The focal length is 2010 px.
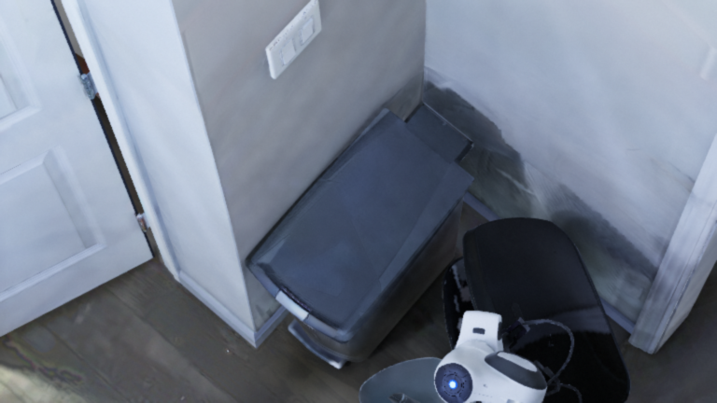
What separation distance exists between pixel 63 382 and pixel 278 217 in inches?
32.65

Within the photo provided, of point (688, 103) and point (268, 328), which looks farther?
point (268, 328)

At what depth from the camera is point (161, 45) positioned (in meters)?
2.91

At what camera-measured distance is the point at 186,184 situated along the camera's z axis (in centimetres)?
360.1

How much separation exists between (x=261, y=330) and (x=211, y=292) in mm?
138

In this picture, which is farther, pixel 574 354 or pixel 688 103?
pixel 574 354

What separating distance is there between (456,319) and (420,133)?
45.1 cm

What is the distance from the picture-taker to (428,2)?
12.018 feet

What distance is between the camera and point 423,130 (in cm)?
386.1

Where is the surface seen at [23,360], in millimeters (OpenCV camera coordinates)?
(-734, 349, 4410)

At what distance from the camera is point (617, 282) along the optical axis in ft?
13.74

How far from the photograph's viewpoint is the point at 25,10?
10.321 ft

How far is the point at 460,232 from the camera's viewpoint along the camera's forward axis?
176.47 inches

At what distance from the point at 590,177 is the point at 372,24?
571mm

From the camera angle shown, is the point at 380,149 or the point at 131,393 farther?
the point at 131,393

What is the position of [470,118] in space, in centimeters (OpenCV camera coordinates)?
(22.4, -16.5, 401.4)

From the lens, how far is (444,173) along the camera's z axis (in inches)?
151.16
